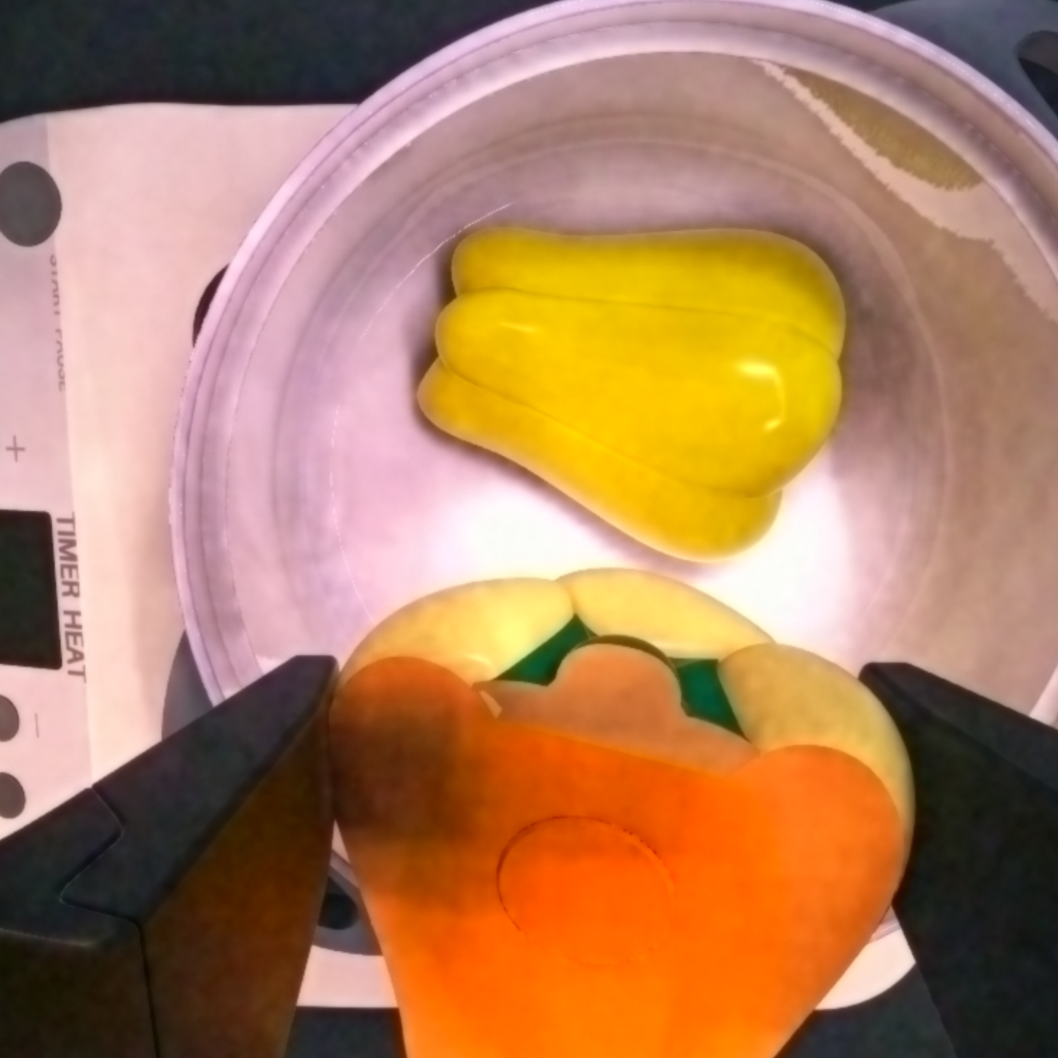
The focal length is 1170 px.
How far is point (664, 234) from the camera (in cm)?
17.4
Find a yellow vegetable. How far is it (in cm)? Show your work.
Location: (702, 354)
Edge pixels: (437, 320), (834, 423)
Size in pixels = sqrt((834 - 437)^2 + (423 - 320)^2) = 410 px
Physical size ≈ 5.7 cm
Distance from the camera = focal length * physical size / size in pixels = 1170 * 5.7 / 410 = 16.3 cm
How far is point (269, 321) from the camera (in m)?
0.141
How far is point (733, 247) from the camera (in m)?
0.168
